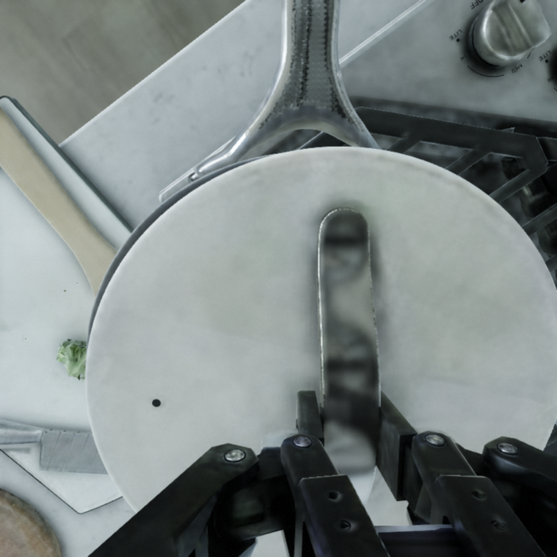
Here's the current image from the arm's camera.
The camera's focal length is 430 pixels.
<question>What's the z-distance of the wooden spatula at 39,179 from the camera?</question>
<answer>The camera is 30.6 centimetres from the wooden spatula at 39,179.</answer>
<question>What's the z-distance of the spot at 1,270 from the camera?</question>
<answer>The camera is 32.8 centimetres from the spot at 1,270.</answer>
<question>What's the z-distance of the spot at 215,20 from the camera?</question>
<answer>The camera is 113.4 centimetres from the spot at 215,20.</answer>
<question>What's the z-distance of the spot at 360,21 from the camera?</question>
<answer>The camera is 31.1 centimetres from the spot at 360,21.</answer>
